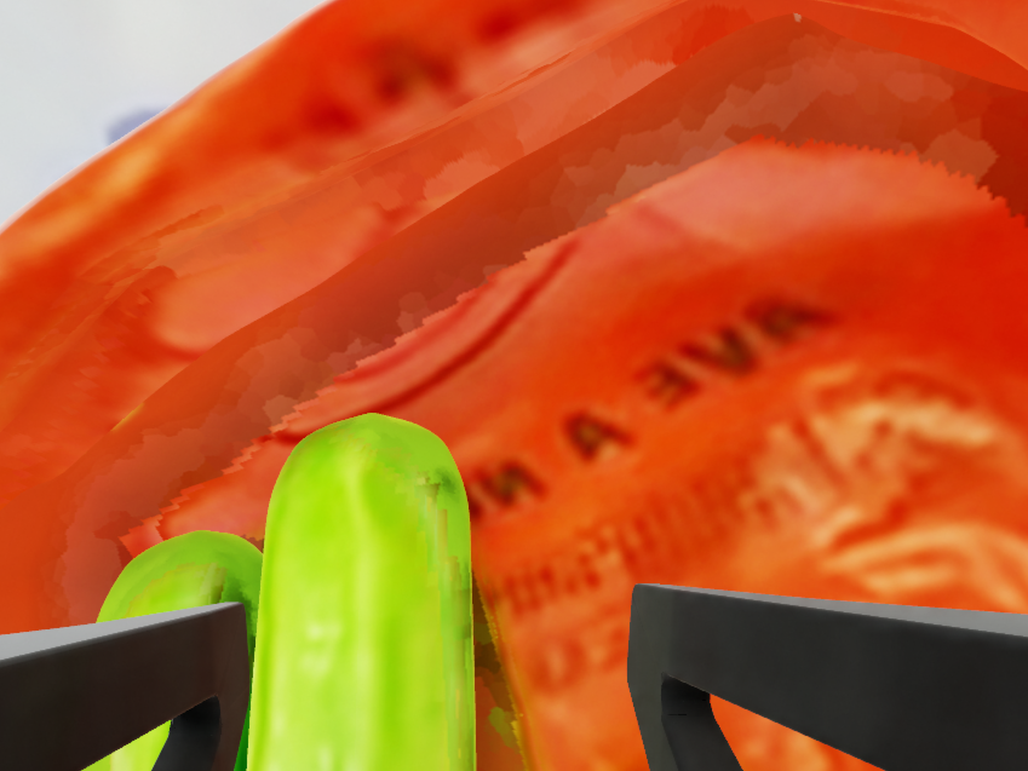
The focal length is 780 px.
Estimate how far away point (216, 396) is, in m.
0.206
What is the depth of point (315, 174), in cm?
11.6
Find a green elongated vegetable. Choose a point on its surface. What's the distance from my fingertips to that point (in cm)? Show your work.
Where the fingertips would meet: pixel (436, 640), depth ≈ 10.6 cm
Green elongated vegetable: pixel (372, 586), depth ≈ 14.6 cm
Forward = object depth − fingertip depth = 14.6 − 10.6 = 4.0 cm
Right of the fingertips ≈ -1.1 cm
Down from the fingertips ≈ -0.1 cm
Total distance = √(forward² + right² + down²) = √(4.0² + (-1.1)² + (-0.1)²) = 4.1 cm
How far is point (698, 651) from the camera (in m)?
0.080
